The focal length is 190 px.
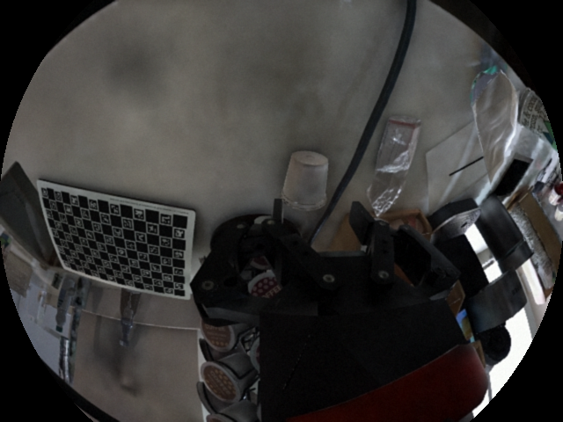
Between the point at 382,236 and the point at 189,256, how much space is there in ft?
0.852

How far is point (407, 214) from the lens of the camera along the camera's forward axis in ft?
0.977

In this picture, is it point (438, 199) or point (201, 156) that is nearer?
point (201, 156)

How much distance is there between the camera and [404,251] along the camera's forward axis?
0.117 metres

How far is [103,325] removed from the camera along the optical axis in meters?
0.379

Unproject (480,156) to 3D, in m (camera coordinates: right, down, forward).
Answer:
(0.372, -0.101, 0.217)

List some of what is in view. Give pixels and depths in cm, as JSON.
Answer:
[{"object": "small plastic bag", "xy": [404, 131], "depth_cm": 16.9}, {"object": "white pod", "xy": [309, 196], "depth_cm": 18.2}]

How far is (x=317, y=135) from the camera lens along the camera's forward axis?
18.2 centimetres

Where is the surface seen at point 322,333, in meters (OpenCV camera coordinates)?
(0.010, 0.030, 0.040)

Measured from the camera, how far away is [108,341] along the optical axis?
34.8 centimetres

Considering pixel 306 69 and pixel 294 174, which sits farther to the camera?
pixel 294 174

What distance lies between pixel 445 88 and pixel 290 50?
7.27 inches

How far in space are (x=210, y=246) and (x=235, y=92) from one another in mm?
215

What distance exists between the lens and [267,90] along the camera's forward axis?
0.142 meters

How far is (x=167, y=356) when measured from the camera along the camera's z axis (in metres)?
0.365

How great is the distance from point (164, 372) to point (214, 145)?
583 mm

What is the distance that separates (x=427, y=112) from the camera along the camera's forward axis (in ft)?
0.536

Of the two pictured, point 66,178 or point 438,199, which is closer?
point 66,178
